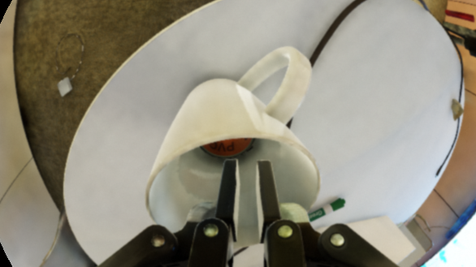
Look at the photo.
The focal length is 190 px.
In the wrist camera image, what side-to-side and up-down translation aligns the tool tip with point (387, 83), in cm?
=> The move is 18.0 cm to the right and 2.7 cm up.
In the wrist camera image, what side-to-side and up-down translation aligns the tool tip with point (239, 84), in cm?
=> The move is 0.6 cm to the left and 3.2 cm up.
Would you need to slide right to line up with point (103, 148)?
=> nope
Along the line the hand is pointing, how far ahead of the fingertips does point (387, 83) lie, in cm?
=> Still 12.1 cm.
From the tips of the fingers, how far forward along the approach axis is point (239, 84), in cm?
=> Looks like 5.8 cm.
